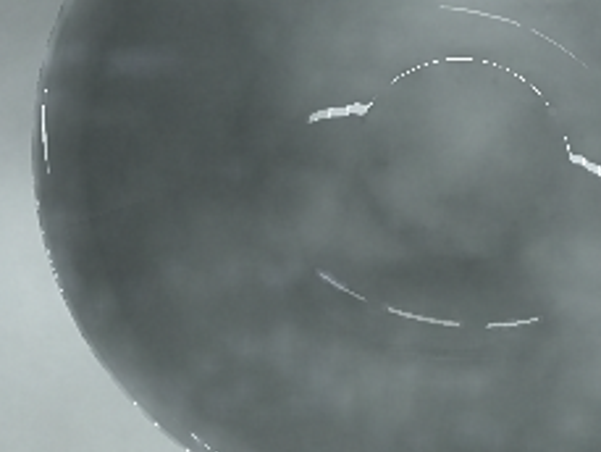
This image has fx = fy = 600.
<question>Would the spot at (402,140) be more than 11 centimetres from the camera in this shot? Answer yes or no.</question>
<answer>yes</answer>
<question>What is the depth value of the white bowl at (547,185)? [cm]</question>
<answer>17.7 centimetres</answer>
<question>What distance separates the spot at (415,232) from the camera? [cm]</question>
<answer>19.7 centimetres</answer>
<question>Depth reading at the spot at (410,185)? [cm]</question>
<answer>19.3 centimetres</answer>
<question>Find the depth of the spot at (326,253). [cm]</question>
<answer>19.7 centimetres</answer>
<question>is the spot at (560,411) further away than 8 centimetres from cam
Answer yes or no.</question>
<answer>yes</answer>
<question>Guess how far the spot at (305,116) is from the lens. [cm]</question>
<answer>18.8 centimetres</answer>
